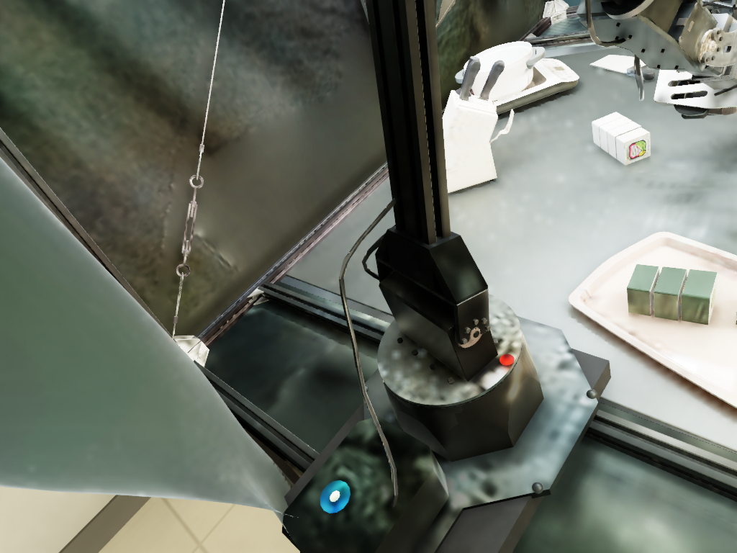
Input: Depth-wise, the white block located at [627, 153] or the spot at pixel [173, 418]: which comes first? Answer in a sentence.
Output: It's the spot at pixel [173, 418].
Input: Based on this photo, what's the distance between the spot at pixel [635, 549] and the green sliced block located at [702, 296], in metres? Tell me briefly.
Output: About 0.225m.
Input: Guess how far the green sliced block located at [702, 296] is from the lens. (Unit: metres) Tell me briefly.
Output: Maybe 0.432m.
